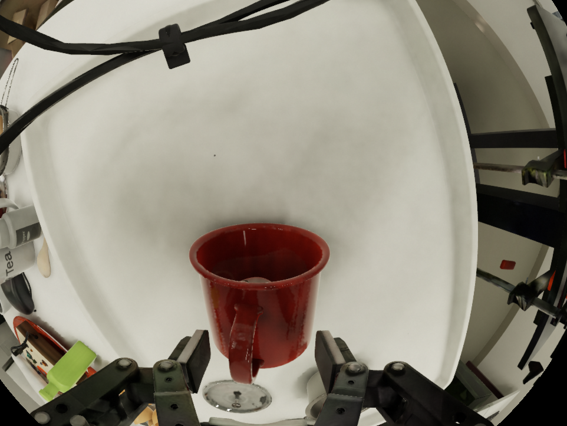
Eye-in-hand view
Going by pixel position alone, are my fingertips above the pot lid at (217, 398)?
Yes.

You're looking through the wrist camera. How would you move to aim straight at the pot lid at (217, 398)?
6.7 centimetres left and 18.7 centimetres down should do it.

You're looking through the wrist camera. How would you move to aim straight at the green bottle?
26.3 centimetres left and 15.1 centimetres down should do it.

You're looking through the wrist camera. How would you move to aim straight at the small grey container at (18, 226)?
28.0 centimetres left and 4.9 centimetres up should do it.

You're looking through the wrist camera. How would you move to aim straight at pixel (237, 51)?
2.3 centimetres left and 21.5 centimetres up should do it.

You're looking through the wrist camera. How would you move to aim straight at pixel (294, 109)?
2.4 centimetres right and 16.3 centimetres up should do it.

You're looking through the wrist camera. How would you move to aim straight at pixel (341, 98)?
6.6 centimetres right and 17.6 centimetres up should do it.

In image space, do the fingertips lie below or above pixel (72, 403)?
In the image, the fingertips are above pixel (72, 403).

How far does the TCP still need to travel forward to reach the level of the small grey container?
2.3 centimetres from the fingertips.

